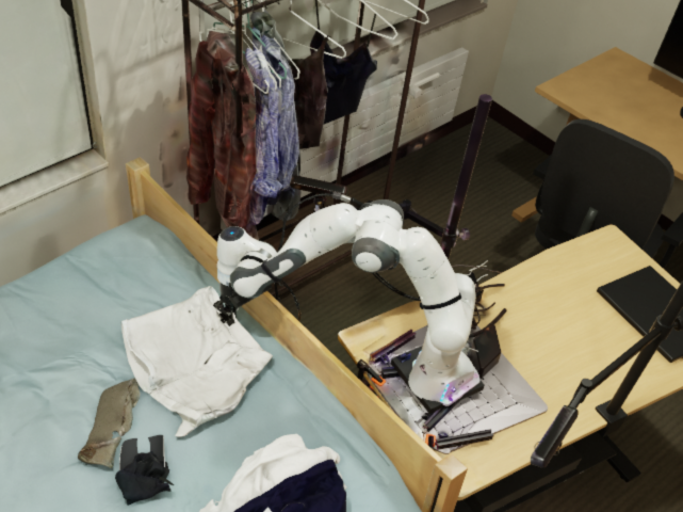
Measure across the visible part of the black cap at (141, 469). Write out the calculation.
Physical size: about 15.1 cm
Edges: (115, 474), (168, 464)
Apparent size = sqrt((168 - 115)^2 + (474 - 464)^2) = 54 px
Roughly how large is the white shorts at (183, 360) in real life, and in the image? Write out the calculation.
Physical size: about 36.8 cm
Edges: (143, 390), (238, 321)
Apparent size = sqrt((238 - 143)^2 + (390 - 321)^2) = 117 px
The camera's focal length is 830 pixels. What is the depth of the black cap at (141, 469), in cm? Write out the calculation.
Depth = focal length * physical size / apparent size = 830 * 15.1 / 54 = 232.1 cm
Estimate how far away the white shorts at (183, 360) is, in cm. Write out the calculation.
Depth = focal length * physical size / apparent size = 830 * 36.8 / 117 = 261.1 cm
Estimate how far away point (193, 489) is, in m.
2.317
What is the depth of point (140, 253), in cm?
289.7
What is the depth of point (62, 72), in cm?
301.1
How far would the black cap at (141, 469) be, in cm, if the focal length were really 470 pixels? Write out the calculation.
Depth = focal length * physical size / apparent size = 470 * 15.1 / 54 = 131.4 cm
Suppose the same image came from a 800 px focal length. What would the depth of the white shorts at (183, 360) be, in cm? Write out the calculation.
Depth = focal length * physical size / apparent size = 800 * 36.8 / 117 = 251.6 cm
